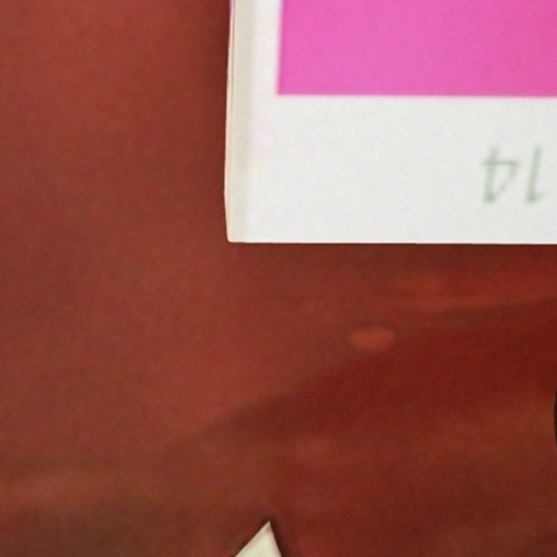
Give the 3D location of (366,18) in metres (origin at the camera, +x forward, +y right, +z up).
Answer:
(0.178, 0.016, 0.048)

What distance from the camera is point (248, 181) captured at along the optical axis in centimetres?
19.4

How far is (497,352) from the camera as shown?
27.6 centimetres

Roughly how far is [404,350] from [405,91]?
4.05 inches

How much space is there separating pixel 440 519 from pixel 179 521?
0.255ft

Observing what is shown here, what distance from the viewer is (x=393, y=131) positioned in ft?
0.63

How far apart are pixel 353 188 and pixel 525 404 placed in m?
0.12

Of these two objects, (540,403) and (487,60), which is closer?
(487,60)

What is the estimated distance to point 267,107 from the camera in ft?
0.61

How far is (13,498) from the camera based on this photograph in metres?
0.29

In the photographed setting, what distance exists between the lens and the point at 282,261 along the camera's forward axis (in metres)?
0.26

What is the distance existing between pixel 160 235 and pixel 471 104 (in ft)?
0.30

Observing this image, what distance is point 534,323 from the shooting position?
0.27 m

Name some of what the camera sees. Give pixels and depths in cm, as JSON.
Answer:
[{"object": "small white paper scrap", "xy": [262, 545], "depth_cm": 30.6}]

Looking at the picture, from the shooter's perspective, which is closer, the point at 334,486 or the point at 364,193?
the point at 364,193

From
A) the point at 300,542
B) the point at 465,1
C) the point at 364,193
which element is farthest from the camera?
the point at 300,542

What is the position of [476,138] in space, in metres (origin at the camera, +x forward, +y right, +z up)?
(0.193, 0.038, 0.027)

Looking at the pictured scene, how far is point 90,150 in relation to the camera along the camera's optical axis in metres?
0.23
